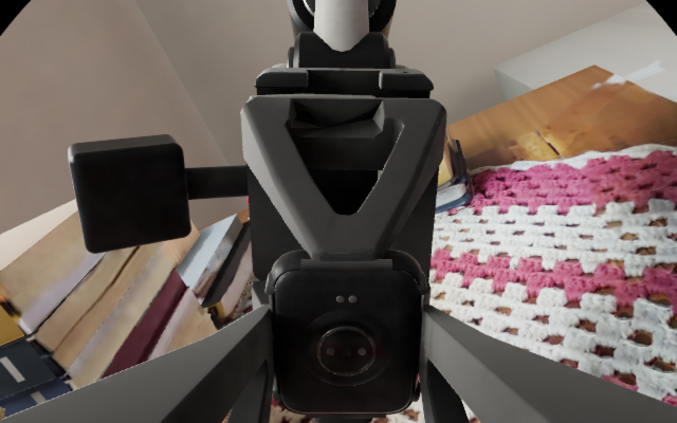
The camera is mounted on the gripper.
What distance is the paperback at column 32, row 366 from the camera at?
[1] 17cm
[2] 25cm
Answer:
[2]
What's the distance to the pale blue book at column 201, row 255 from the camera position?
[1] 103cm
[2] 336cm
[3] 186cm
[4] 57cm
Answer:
[4]
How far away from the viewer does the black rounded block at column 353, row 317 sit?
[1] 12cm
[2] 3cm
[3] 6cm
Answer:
[1]
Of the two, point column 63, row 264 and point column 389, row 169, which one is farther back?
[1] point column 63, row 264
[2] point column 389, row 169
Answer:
[1]
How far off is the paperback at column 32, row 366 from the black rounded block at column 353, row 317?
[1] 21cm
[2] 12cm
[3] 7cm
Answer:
[1]
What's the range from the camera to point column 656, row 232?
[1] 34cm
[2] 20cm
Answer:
[1]
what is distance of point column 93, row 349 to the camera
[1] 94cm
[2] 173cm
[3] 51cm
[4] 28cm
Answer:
[4]
